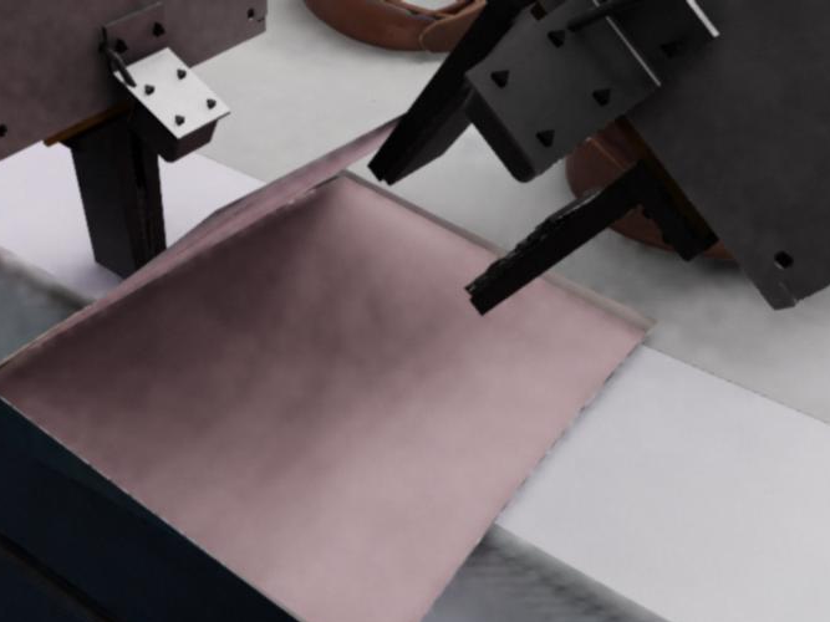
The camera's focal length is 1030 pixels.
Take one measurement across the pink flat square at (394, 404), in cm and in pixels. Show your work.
Physical size ≈ 15.1 cm
Endpoints: (180, 238), (513, 497)
Apparent size = √((513 - 180)² + (497 - 238)²) = 422 px
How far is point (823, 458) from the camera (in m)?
0.399
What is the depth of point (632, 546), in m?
0.364
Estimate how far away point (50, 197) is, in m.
0.499
